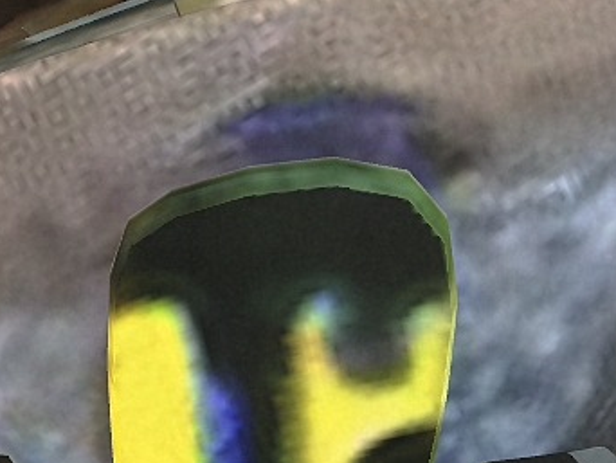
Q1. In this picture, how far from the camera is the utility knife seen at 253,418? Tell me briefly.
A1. Around 6.9 cm.

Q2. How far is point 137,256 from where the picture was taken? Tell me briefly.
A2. Close to 6.6 cm.

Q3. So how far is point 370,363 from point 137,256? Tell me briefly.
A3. Best guess: 2.7 cm.

